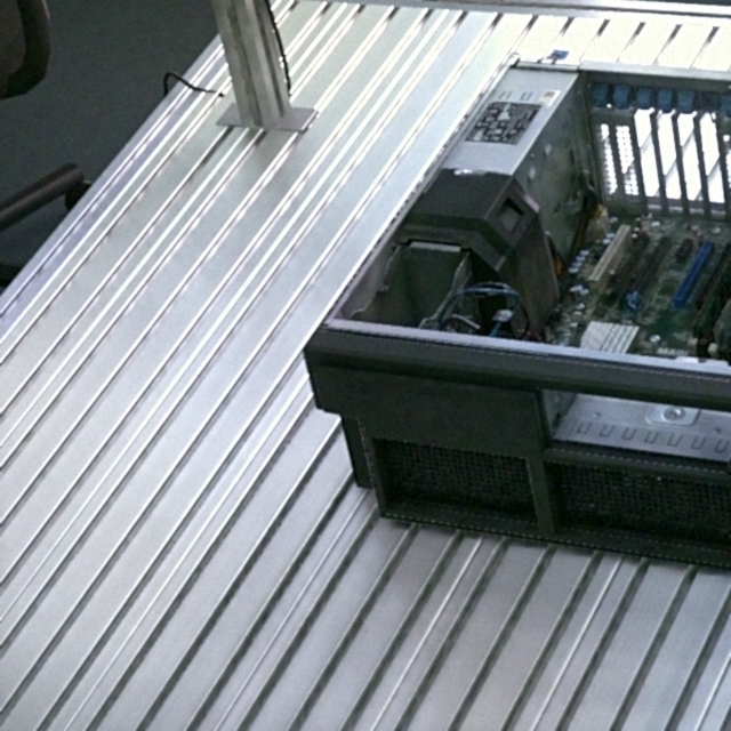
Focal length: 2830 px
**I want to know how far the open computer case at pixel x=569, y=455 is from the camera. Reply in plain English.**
Measured from the camera, the open computer case at pixel x=569, y=455 is 7.2 feet away.

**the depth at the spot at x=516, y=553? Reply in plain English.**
The distance from the camera to the spot at x=516, y=553 is 7.5 feet.

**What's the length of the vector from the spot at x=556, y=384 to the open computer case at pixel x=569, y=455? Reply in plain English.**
Between the spot at x=556, y=384 and the open computer case at pixel x=569, y=455, the distance is 0.2 feet.

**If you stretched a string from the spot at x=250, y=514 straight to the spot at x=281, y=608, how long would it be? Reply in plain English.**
Taking depth into account, the spot at x=250, y=514 and the spot at x=281, y=608 are 0.4 feet apart.

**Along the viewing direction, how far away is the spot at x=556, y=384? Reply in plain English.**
The camera sees the spot at x=556, y=384 at a depth of 7.1 feet.

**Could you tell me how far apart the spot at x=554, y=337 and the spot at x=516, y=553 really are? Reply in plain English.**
As the crow flies, the spot at x=554, y=337 to the spot at x=516, y=553 is 0.8 feet.

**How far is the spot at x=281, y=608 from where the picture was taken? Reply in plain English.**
The camera's distance to the spot at x=281, y=608 comes out to 7.5 feet.

